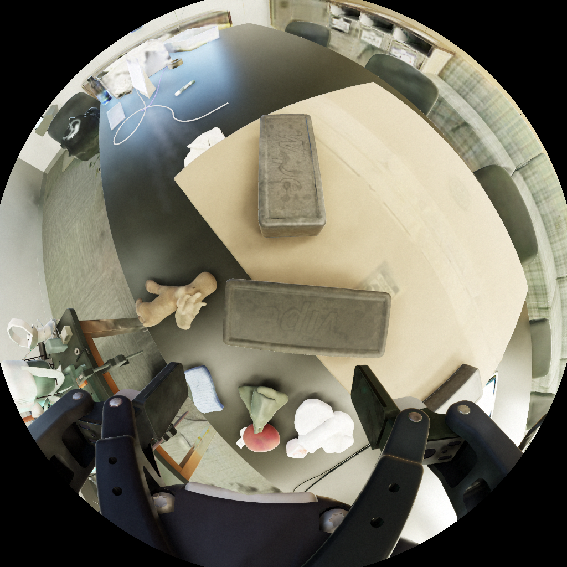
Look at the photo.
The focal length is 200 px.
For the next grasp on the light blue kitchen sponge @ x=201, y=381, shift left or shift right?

left

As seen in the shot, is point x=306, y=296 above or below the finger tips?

above

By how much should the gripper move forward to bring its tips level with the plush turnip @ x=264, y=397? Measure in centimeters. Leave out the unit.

24.9

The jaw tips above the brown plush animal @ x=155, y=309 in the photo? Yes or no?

no

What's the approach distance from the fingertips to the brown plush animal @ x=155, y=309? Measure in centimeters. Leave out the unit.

25.2

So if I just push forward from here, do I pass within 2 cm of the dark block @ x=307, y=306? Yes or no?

no

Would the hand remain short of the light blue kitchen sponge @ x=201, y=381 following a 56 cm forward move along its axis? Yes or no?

no

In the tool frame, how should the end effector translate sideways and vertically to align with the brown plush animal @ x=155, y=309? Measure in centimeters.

left by 25.4 and down by 3.3

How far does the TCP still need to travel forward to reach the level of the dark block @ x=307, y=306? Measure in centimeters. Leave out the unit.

4.2

